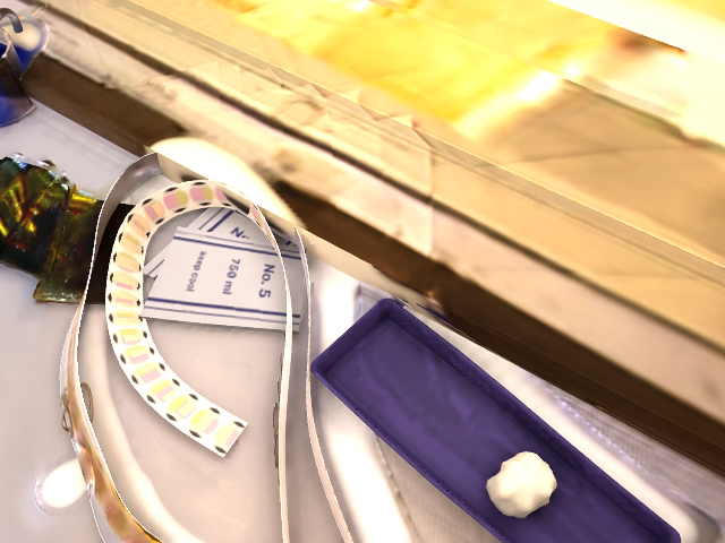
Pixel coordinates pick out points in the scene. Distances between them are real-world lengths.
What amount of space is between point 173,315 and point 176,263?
0.042 metres

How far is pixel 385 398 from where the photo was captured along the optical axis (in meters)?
0.415

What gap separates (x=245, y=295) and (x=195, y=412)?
86 mm

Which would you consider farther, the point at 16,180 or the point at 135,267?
the point at 16,180

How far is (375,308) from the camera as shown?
0.429 meters

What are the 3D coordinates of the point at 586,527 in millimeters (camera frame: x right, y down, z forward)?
(128, 146, 374)

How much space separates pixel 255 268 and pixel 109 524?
185 mm

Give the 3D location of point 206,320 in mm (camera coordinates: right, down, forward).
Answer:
(-105, 33, 441)

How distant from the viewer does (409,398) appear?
41.5 centimetres

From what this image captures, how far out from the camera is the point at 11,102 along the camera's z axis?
53.0 cm

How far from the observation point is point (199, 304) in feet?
1.468

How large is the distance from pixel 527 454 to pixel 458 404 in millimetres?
55

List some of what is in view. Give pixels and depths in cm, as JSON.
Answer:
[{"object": "printed label sheets", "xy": [233, 286], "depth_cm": 45.5}, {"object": "white lumpy ball", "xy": [519, 487], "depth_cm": 36.0}]

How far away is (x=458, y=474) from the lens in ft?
1.280

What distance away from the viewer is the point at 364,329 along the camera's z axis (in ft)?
1.420

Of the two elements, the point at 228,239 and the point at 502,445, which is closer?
the point at 502,445

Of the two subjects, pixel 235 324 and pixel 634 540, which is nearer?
pixel 634 540

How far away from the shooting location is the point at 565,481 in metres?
0.388
